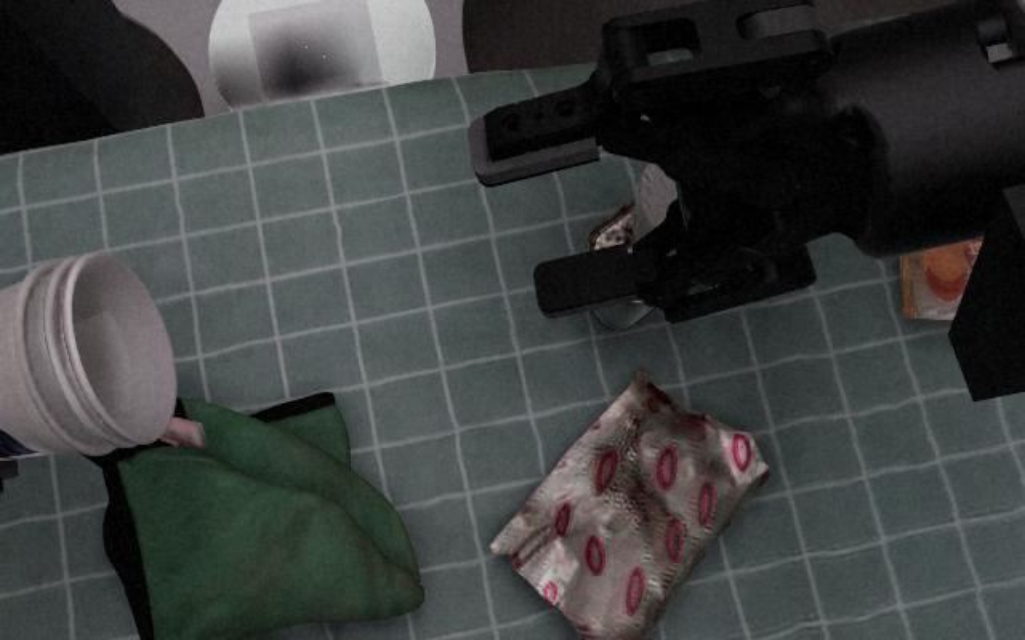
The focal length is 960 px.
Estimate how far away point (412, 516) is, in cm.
57.8
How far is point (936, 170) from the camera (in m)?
0.279
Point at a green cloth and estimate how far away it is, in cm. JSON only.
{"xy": [192, 519], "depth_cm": 49.9}
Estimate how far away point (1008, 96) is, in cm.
27.3
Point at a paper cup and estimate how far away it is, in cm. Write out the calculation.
Location: (85, 293)
Opposite edges: (83, 254), (146, 444)
Apparent size = √((146 - 83)² + (444 - 254)²) = 200 px
Real size ≈ 7.2 cm
Distance = focal length · real size / apparent size = 960 · 7.2 / 200 = 34.6 cm
